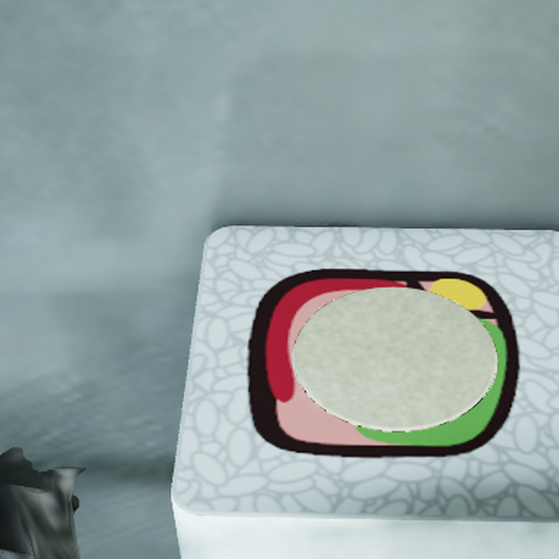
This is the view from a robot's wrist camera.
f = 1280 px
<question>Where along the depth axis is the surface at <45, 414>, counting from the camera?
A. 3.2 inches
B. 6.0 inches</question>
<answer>B</answer>
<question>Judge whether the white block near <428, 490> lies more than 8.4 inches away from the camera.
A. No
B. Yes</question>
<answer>A</answer>
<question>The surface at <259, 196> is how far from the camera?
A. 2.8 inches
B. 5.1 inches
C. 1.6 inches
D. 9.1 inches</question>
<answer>B</answer>
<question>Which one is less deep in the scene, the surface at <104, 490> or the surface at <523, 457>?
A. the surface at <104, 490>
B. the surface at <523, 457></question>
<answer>B</answer>
